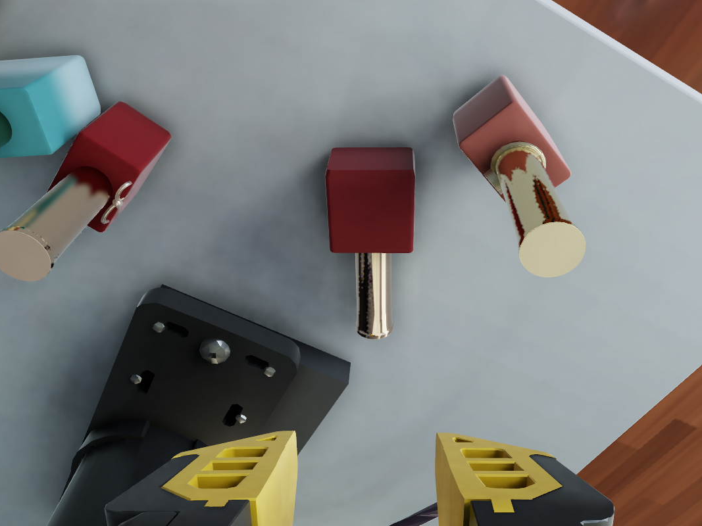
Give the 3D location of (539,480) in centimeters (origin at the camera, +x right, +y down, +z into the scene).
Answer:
(3.8, 4.4, 11.8)

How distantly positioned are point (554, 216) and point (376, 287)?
105mm

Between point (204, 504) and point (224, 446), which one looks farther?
point (224, 446)

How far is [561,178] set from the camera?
0.176 meters

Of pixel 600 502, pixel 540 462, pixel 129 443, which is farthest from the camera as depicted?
pixel 129 443

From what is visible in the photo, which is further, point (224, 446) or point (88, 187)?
point (88, 187)

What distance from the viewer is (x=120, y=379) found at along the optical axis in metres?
0.258

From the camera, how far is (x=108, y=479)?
0.249 m

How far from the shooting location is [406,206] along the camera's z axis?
0.204 metres

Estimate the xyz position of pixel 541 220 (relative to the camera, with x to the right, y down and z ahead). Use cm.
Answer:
(4.3, -1.0, 13.1)

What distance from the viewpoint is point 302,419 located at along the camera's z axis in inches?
10.89

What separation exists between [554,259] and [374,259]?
95mm

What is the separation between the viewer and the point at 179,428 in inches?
10.74

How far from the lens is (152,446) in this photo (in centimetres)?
26.5

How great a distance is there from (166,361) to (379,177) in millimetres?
122

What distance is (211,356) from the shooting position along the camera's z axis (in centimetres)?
24.3

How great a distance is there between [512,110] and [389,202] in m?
0.054

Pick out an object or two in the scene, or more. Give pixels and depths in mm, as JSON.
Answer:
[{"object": "dark red polish bottle", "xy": [382, 206], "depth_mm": 204}, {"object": "turquoise polish bottle", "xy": [46, 87], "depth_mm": 181}]
